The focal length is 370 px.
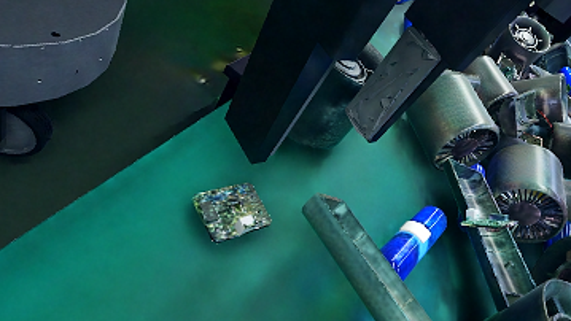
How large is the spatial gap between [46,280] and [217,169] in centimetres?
6.9

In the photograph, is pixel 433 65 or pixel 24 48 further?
pixel 24 48

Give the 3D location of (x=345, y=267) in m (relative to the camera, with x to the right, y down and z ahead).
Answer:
(0.021, 0.036, 0.121)

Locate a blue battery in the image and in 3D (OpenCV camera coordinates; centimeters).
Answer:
(422,235), at (6.8, 3.7, 17.1)

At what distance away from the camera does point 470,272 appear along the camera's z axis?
0.200 m

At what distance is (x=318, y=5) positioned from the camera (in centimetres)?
6.8

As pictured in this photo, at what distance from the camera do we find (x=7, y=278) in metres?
0.118

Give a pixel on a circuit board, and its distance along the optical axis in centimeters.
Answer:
(229, 207), 15.5 centimeters

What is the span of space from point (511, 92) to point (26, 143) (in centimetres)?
94.6

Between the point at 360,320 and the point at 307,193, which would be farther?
the point at 307,193

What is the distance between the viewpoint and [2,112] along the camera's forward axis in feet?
2.663

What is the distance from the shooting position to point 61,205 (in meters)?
0.918

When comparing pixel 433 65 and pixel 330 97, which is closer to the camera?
pixel 433 65

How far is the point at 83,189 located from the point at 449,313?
944 mm

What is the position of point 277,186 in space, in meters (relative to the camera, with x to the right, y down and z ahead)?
(-0.001, 0.012, 0.178)

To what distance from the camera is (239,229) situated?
0.148 meters

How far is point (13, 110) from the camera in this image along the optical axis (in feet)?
2.726

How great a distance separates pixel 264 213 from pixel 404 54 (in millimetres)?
87

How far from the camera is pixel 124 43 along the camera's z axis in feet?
4.320
